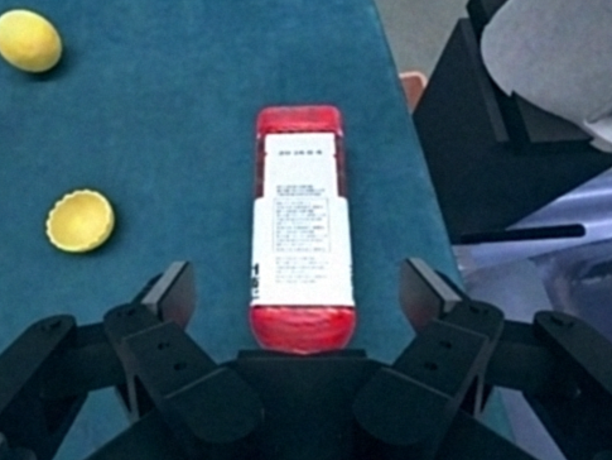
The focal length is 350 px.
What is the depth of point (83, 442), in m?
0.224
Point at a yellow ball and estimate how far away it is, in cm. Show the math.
Pixel: (28, 32)
Edges: (15, 65), (39, 16)
Apparent size = sqrt((39 - 15)^2 + (65 - 16)^2) = 55 px
True size ≈ 4.9 cm
Depth = focal length * true size / apparent size = 350 * 4.9 / 55 = 31.2 cm
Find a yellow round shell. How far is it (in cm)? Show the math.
Pixel: (87, 230)
Edges: (48, 220), (113, 220)
Apparent size = 113 - 48 = 65 px
True size ≈ 4.9 cm
Depth = focal length * true size / apparent size = 350 * 4.9 / 65 = 26.4 cm
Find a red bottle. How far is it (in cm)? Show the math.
Pixel: (304, 229)
Edges: (253, 230), (349, 230)
Apparent size = 349 - 253 = 96 px
True size ≈ 5.7 cm
Depth = focal length * true size / apparent size = 350 * 5.7 / 96 = 20.8 cm
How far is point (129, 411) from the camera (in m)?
0.092
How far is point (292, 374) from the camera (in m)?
0.077
